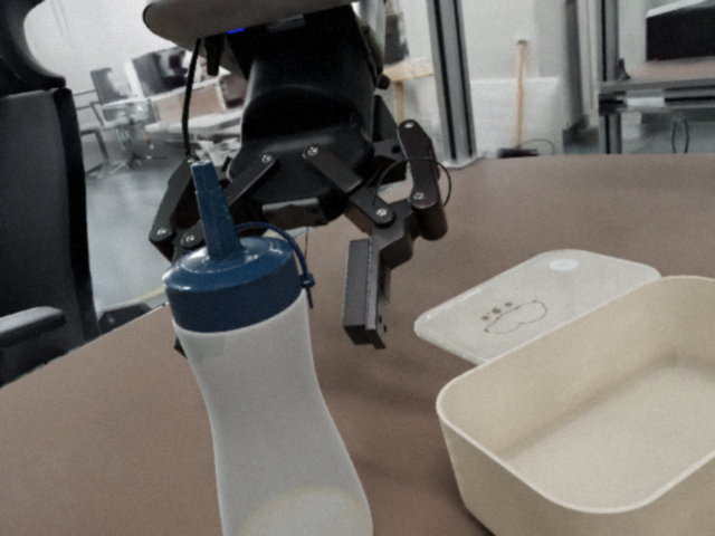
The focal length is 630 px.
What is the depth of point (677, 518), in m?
0.237
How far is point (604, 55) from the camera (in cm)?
139.7
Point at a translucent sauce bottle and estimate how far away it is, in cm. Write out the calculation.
Pixel: (303, 472)
Edge pixels: (213, 441), (329, 414)
Size in the image = sqrt((329 - 213)^2 + (441 - 414)^2) = 119 px
Real size: about 5.2 cm
Depth = focal length * real size / size in the image = 630 * 5.2 / 119 = 27.5 cm
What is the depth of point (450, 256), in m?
0.634
